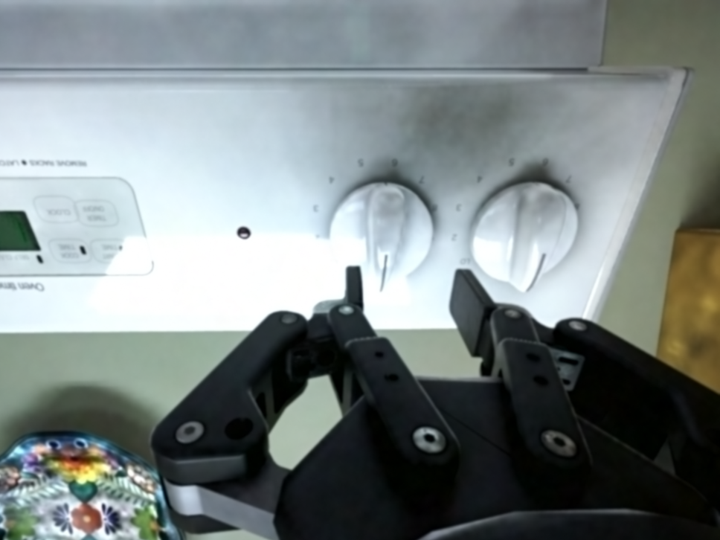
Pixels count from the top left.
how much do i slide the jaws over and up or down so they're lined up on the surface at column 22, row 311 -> Go 0.211 meters to the left and 0.033 meters down.
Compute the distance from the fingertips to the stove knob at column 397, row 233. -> The fingertips are 0.024 meters from the stove knob at column 397, row 233.
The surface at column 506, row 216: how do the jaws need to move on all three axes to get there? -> 0.052 meters to the right, 0.025 meters up and 0.026 meters forward to get there.
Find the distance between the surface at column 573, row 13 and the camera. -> The camera is 0.212 meters from the surface at column 573, row 13.
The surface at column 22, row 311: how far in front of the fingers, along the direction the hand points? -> About 0.034 meters along the axis.
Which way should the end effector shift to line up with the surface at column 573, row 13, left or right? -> It's right for the surface at column 573, row 13.
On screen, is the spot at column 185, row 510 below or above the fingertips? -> In the photo, the spot at column 185, row 510 is below the fingertips.
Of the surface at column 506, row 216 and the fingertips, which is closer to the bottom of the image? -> The fingertips are nearer the bottom of the image than the surface at column 506, row 216.
